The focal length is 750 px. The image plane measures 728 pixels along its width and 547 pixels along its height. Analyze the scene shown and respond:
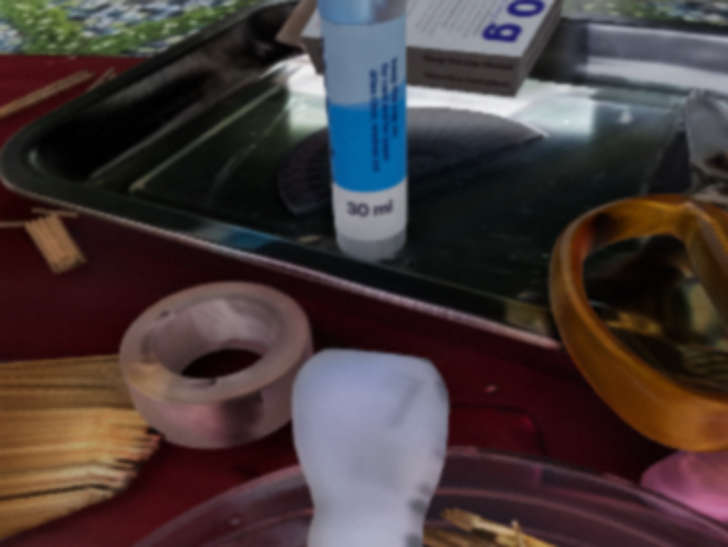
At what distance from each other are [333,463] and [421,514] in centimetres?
1.8

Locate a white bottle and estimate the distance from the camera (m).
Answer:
(341,407), 0.140 m

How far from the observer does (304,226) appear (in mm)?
244

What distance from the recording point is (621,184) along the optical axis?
10.08 inches

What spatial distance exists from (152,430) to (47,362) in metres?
0.042

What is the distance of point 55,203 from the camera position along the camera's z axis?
0.224 metres

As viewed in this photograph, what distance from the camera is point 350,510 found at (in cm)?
12.5

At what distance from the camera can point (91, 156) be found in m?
0.280

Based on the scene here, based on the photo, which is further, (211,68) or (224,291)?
(211,68)

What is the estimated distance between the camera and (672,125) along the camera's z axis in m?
0.289

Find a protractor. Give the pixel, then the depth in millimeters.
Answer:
[461, 144], 282 millimeters

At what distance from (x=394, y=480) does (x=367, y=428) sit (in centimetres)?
1.1

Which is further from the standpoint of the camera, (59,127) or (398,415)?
(59,127)

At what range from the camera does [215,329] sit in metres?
0.197

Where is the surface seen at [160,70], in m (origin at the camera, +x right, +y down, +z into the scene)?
(-0.082, -0.081, 0.310)

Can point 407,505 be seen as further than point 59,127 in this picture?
No

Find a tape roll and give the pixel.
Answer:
[156,369]

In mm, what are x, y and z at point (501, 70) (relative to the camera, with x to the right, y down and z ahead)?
(52, -77, 300)

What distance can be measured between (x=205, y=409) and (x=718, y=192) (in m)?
0.153

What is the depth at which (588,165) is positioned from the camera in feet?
0.878
